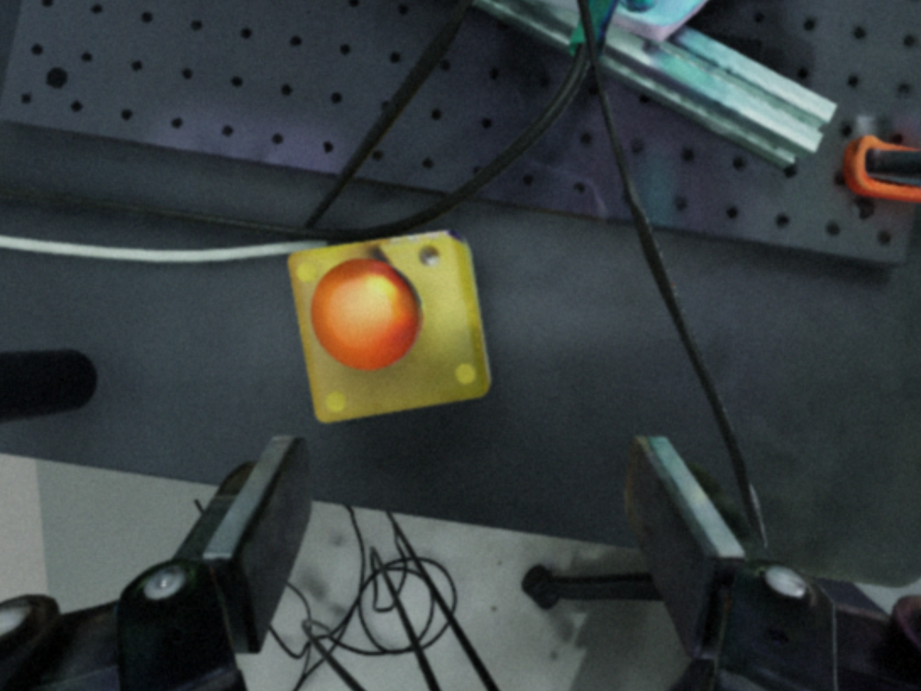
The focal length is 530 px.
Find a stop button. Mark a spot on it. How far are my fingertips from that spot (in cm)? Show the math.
Where the fingertips would meet: at (468, 455), depth ≈ 13.0 cm
Stop button: at (407, 295), depth ≈ 18.5 cm
Ahead = object depth − fingertip depth = 18.5 − 13.0 = 5.5 cm
Right of the fingertips ≈ -2.0 cm
Down from the fingertips ≈ -3.8 cm
Total distance = √(ahead² + right² + down²) = √(5.5² + (-2.0)² + (-3.8)²) = 7.0 cm
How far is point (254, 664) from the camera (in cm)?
103.2
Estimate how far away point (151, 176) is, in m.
0.276
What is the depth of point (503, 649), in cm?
103.2
